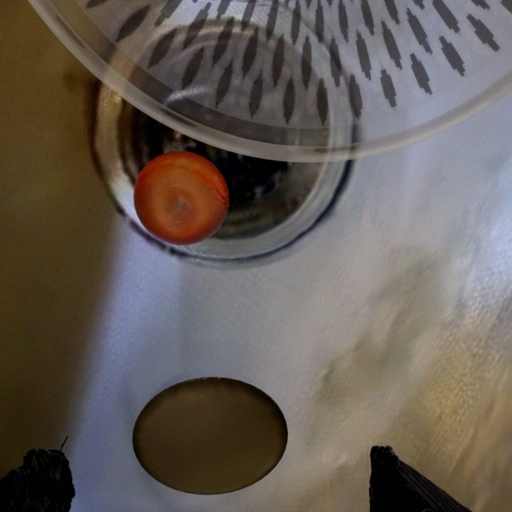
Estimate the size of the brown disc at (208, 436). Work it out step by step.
Physical size ≈ 8.0 cm
Opposite edges: (132, 436), (287, 436)
Apparent size = 287 - 132 = 155 px
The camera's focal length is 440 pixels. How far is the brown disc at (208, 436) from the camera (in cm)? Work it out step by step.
Distance = focal length · physical size / apparent size = 440 · 8.0 / 155 = 22.7 cm
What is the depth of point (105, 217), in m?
0.204
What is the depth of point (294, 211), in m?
0.208
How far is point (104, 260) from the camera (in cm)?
21.1
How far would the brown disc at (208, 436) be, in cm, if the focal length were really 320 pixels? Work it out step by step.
Distance = focal length · physical size / apparent size = 320 · 8.0 / 155 = 16.5 cm
